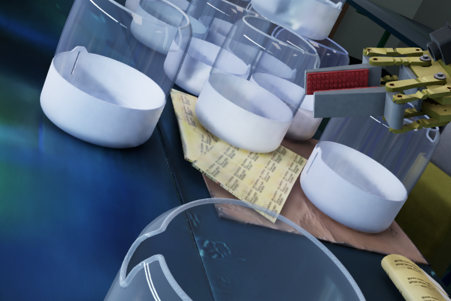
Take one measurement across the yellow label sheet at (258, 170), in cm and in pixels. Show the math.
Actual size ≈ 14.9 cm
Edges: (212, 146), (291, 188)
Size in the image = √((291 − 212)² + (188 − 146)²) = 89 px
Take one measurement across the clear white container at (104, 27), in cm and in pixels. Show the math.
Actual size ≈ 16.8 cm
Edges: (58, 44), (172, 88)
Size in the image = √((172 − 58)² + (88 − 44)²) = 122 px
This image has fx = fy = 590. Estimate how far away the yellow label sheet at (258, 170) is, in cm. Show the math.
Depth = focal length × actual size / size in the image = 590 × 14.9 / 89 = 98.8 cm
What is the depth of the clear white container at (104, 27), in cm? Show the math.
Depth = focal length × actual size / size in the image = 590 × 16.8 / 122 = 81.2 cm
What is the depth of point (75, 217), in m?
0.677
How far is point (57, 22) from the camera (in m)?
1.237
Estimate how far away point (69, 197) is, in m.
0.706
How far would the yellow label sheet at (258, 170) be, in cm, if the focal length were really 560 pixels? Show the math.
Depth = focal length × actual size / size in the image = 560 × 14.9 / 89 = 93.8 cm
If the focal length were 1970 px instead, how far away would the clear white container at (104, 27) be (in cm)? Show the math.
Depth = focal length × actual size / size in the image = 1970 × 16.8 / 122 = 271.3 cm
